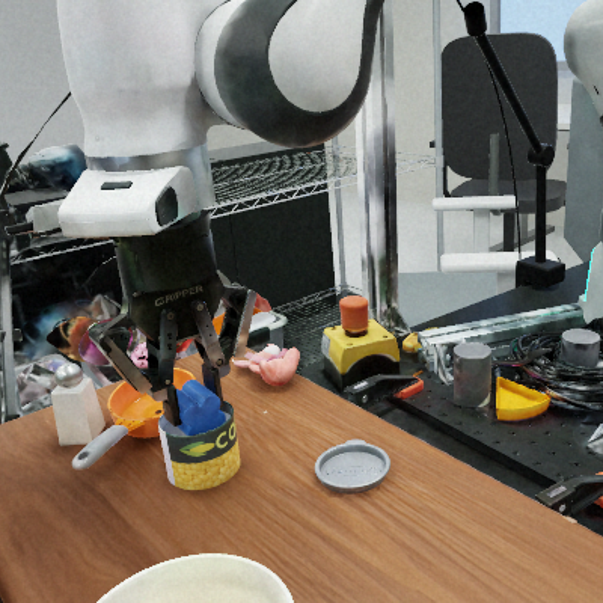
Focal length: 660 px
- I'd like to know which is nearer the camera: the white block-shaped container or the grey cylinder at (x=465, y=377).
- the white block-shaped container
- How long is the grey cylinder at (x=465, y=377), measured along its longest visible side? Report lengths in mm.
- 72 millimetres
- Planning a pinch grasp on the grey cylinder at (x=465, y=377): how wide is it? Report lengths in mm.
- 41 millimetres
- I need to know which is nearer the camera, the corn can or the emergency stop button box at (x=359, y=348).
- the corn can
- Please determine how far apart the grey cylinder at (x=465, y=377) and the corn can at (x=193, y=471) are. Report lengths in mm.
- 312 millimetres
